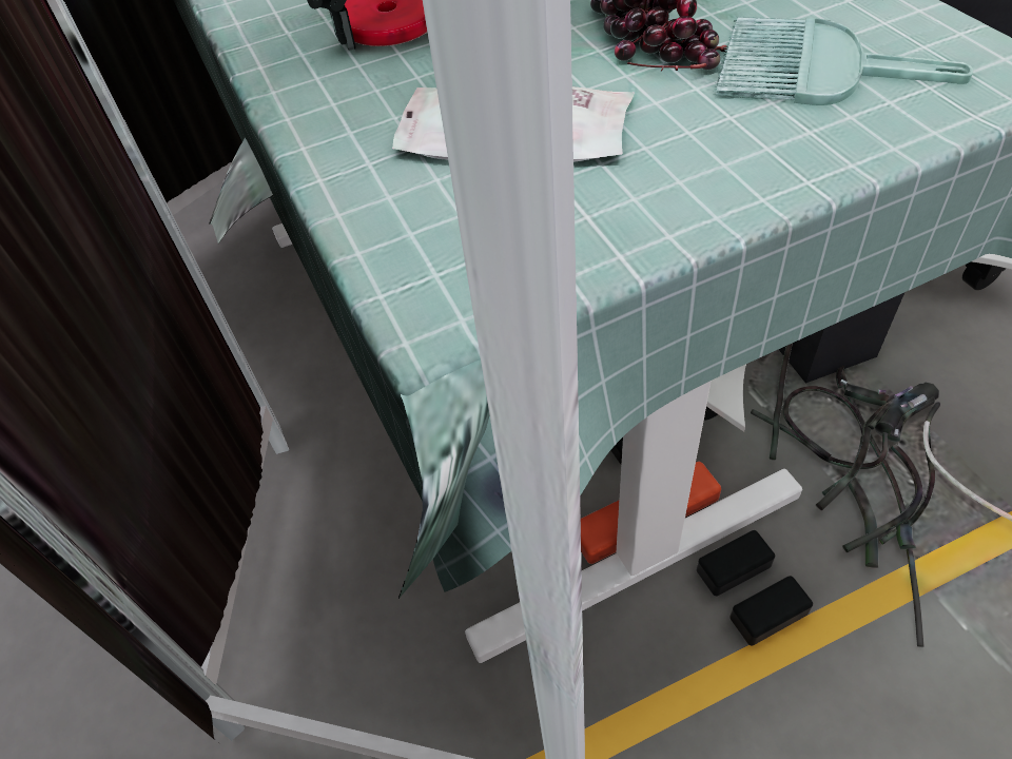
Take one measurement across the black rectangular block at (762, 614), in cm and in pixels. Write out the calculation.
Physical size ≈ 10.4 cm
Endpoints: (737, 629), (804, 591)
Size in the image = sqrt((804 - 737)^2 + (629 - 591)^2) = 77 px
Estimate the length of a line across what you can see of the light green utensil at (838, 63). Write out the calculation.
Physical size ≈ 18.9 cm
Endpoints: (727, 52), (971, 77)
Size in the image = sqrt((971 - 727)^2 + (77 - 52)^2) = 245 px
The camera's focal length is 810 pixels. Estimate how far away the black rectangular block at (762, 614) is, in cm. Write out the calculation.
Depth = focal length * physical size / size in the image = 810 * 10.4 / 77 = 109.4 cm
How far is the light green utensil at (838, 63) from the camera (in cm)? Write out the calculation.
Depth = focal length * physical size / size in the image = 810 * 18.9 / 245 = 62.5 cm
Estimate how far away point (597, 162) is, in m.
0.610
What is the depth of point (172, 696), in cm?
86.2
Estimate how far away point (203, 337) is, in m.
1.034
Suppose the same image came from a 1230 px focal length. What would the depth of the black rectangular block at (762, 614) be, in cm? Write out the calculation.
Depth = focal length * physical size / size in the image = 1230 * 10.4 / 77 = 166.1 cm
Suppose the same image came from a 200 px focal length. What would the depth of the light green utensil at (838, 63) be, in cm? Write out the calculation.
Depth = focal length * physical size / size in the image = 200 * 18.9 / 245 = 15.4 cm
